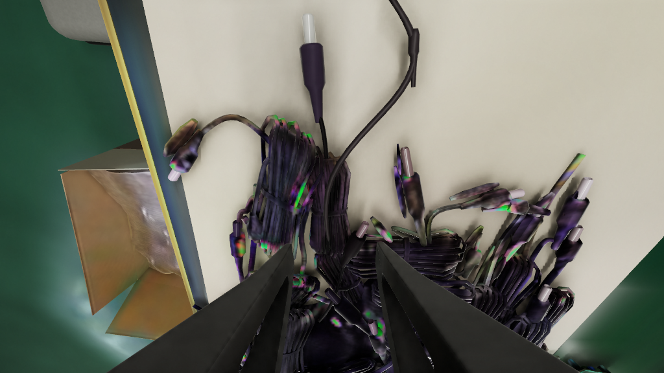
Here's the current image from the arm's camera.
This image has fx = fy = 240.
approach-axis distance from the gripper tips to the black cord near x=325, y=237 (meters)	0.040
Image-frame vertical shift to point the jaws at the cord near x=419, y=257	down
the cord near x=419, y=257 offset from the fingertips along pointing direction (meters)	0.041
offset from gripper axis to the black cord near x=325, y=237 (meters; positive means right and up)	-0.006, -0.022
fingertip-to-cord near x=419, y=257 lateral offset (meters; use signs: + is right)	0.061
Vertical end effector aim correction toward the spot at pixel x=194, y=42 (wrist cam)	up
